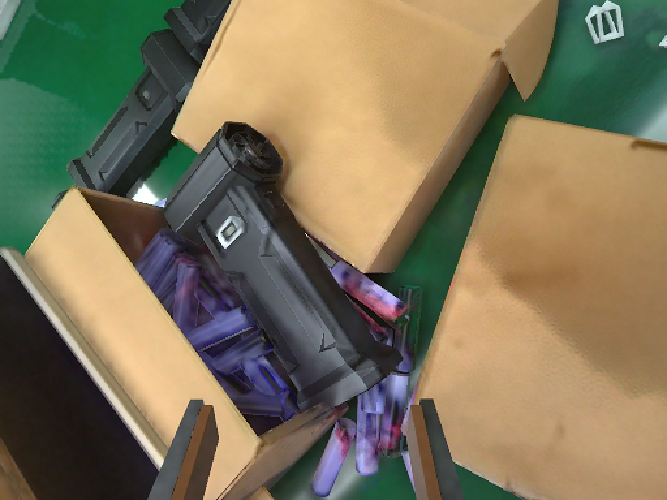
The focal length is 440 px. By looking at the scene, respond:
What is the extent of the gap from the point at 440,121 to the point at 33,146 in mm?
463

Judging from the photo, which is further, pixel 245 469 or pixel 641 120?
pixel 641 120

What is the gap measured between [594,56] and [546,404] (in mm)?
182

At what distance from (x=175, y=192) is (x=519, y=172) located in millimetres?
182

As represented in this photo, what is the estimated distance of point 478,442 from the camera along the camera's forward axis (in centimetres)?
20.3

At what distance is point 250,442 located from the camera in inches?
6.71

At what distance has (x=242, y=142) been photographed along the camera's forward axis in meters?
0.240

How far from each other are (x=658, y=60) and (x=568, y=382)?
169 millimetres

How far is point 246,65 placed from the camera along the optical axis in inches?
10.67

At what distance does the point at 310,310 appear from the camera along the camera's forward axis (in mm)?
222

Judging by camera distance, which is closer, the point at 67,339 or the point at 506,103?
the point at 67,339

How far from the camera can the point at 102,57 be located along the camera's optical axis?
1.443 ft

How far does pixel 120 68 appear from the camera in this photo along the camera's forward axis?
1.402 feet

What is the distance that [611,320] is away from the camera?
18.4 centimetres

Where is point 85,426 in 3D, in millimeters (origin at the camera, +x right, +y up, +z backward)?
(-110, -78, -197)

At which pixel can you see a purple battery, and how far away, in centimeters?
(345, 430), 27.4 centimeters

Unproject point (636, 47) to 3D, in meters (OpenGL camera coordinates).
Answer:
(0.157, 0.105, -0.229)

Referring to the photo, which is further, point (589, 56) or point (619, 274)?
point (589, 56)
